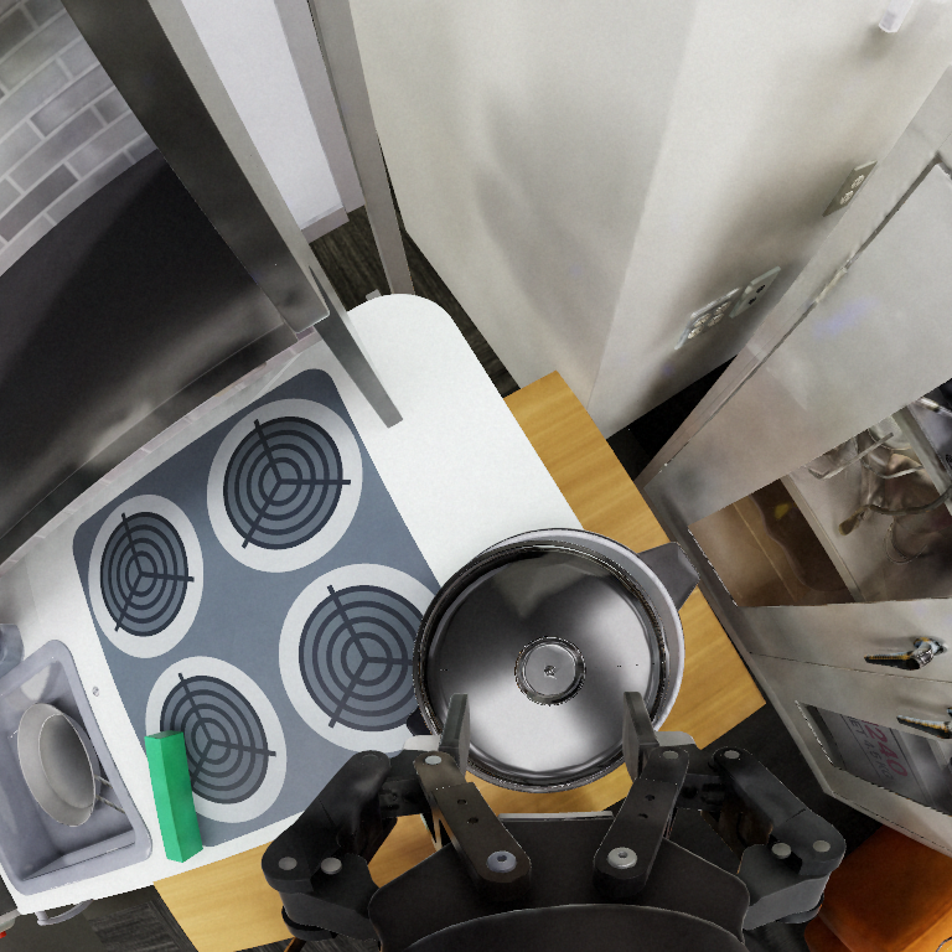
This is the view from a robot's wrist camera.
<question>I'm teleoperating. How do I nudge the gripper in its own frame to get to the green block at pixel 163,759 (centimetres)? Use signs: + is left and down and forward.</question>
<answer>24.2, 9.6, 5.3</answer>
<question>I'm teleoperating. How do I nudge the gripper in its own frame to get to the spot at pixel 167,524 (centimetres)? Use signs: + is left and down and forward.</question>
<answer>26.3, -4.4, 13.2</answer>
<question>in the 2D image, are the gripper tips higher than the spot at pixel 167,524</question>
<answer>no</answer>
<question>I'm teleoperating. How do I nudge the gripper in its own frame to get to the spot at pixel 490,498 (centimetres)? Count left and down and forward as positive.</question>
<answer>3.0, -6.4, 13.8</answer>
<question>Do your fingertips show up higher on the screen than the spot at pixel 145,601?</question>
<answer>no</answer>
